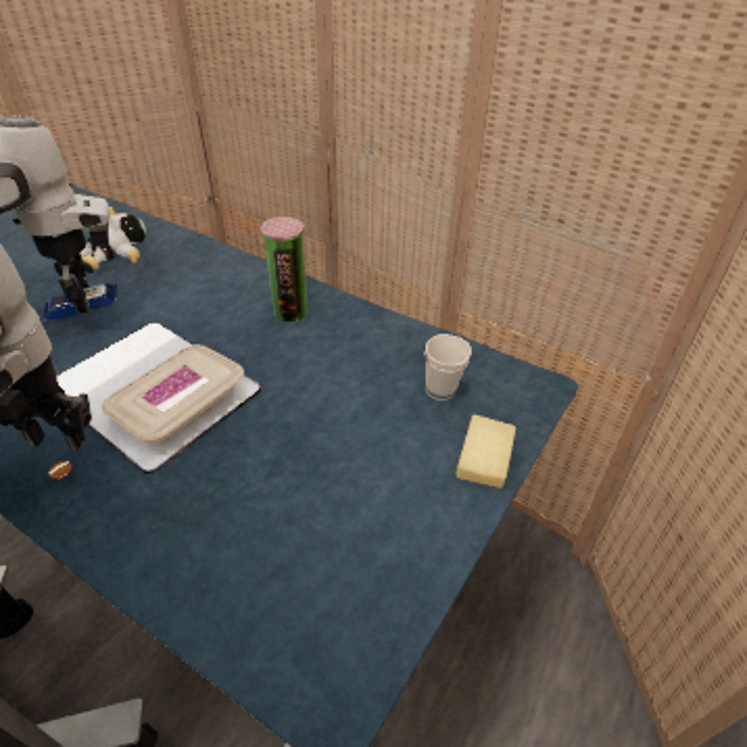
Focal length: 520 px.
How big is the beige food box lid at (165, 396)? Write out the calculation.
Physical size ≈ 19.1 cm
Endpoints: (123, 423), (227, 357)
Size in the image = √((227 − 123)² + (423 − 357)²) = 123 px
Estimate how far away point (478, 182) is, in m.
1.091
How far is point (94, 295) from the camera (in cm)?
98.7
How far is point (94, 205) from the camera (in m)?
0.901
